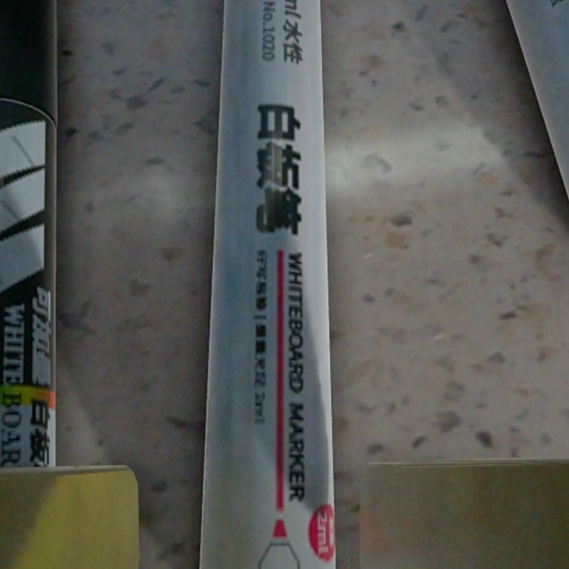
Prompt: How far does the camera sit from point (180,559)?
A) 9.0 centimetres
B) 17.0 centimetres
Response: A

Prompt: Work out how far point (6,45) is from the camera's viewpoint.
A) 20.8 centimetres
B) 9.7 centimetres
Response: B

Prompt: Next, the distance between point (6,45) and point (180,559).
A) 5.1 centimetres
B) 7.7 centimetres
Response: B

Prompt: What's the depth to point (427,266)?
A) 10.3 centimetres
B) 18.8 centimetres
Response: A

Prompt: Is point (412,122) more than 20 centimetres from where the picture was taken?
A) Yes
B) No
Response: B

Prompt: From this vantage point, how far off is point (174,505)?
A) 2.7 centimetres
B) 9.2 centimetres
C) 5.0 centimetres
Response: B

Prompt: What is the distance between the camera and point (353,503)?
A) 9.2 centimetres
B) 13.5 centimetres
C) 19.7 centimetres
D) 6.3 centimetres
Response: A

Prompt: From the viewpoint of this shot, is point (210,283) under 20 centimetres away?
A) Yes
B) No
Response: A

